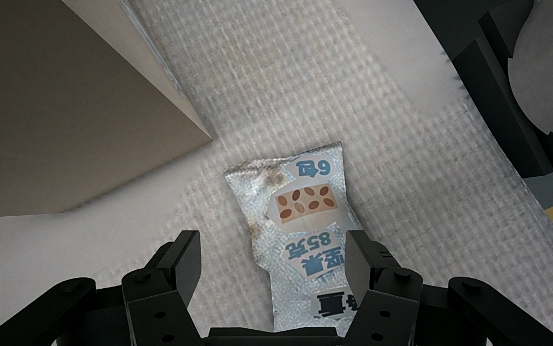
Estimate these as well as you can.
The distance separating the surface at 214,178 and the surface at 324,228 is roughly 4.4 inches.
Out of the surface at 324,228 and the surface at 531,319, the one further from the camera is the surface at 324,228.
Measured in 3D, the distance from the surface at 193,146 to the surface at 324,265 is 6.0 inches.
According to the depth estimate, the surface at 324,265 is 11.0 inches from the camera.
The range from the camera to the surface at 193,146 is 12.3 inches.
